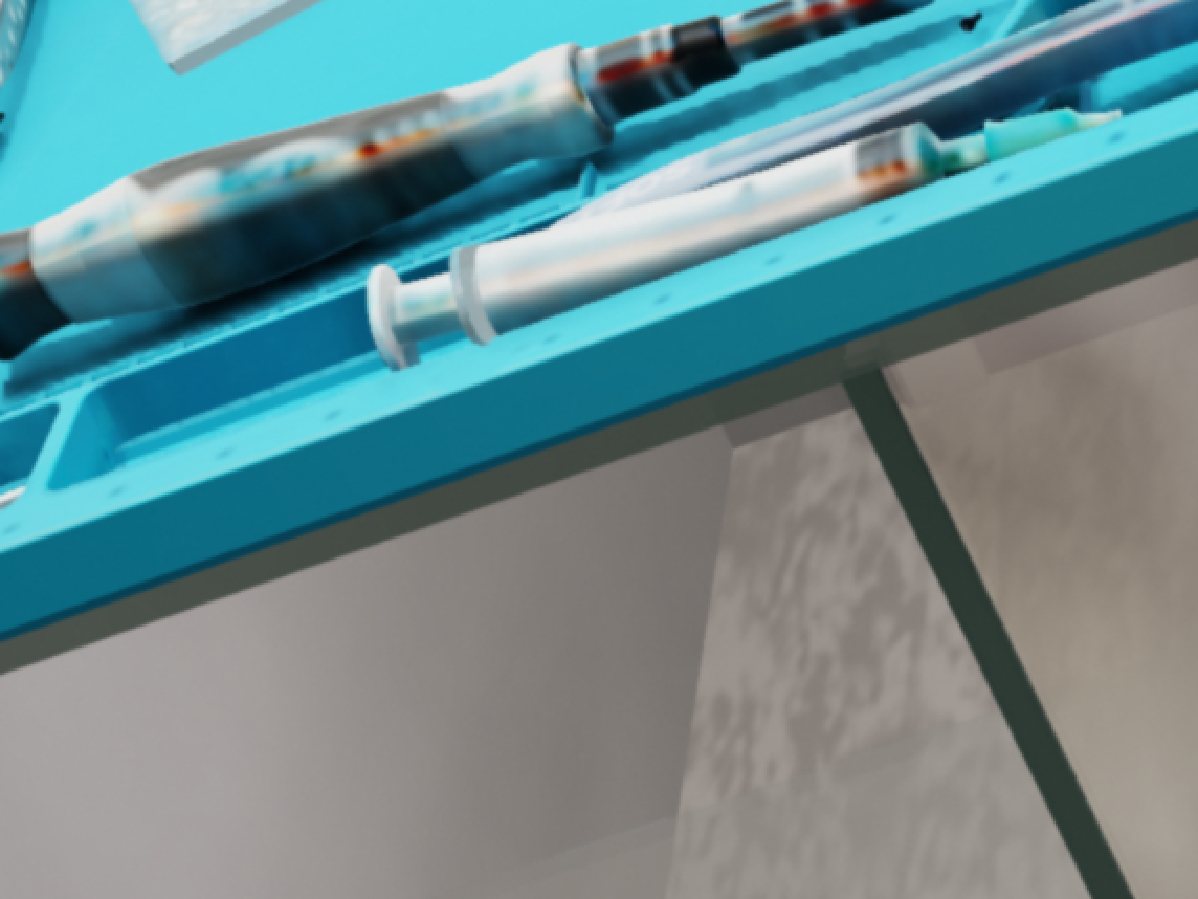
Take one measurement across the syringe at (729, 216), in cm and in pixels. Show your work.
Physical span ~ 9.8 cm
Edge pixels: (370, 323), (1080, 113)
Span in the image = sqrt((1080 - 370)**2 + (323 - 113)**2) = 740 px
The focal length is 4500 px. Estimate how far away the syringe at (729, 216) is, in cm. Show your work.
Depth = focal length * physical span / span in the image = 4500 * 9.8 / 740 = 59.6 cm
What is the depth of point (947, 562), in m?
0.59
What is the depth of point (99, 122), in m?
0.74
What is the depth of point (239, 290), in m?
0.65
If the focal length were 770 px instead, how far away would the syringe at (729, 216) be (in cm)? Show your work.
Depth = focal length * physical span / span in the image = 770 * 9.8 / 740 = 10.2 cm
